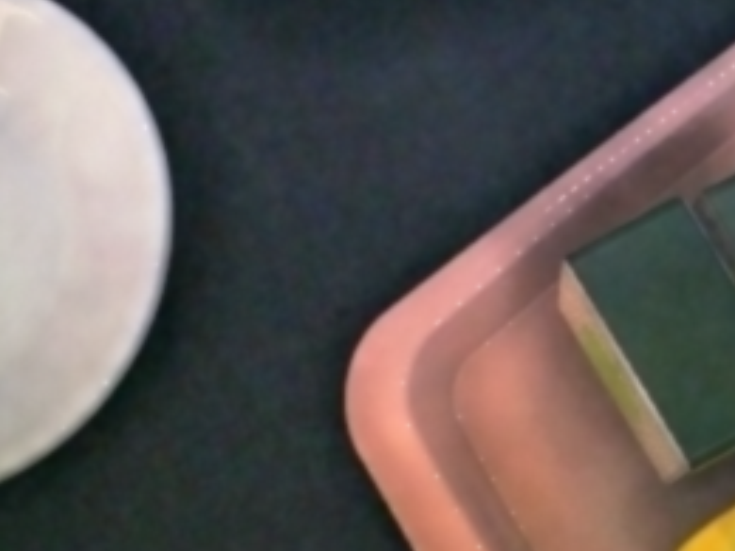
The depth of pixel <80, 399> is 0.33 m.
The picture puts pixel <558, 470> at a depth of 0.33 m.
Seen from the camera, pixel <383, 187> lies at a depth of 0.34 m.
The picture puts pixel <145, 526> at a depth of 0.33 m.
